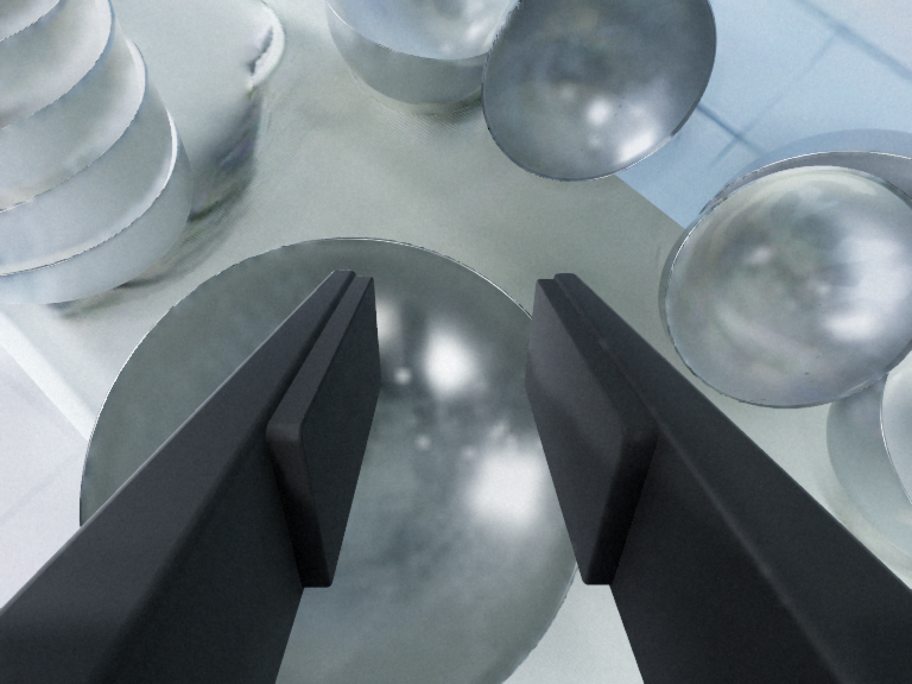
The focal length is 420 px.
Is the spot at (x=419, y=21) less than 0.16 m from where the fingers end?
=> No
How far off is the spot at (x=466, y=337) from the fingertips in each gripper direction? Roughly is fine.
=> Right by 0.00 m, down by 0.03 m and forward by 0.06 m
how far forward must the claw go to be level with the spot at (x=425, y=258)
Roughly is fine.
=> 0.06 m
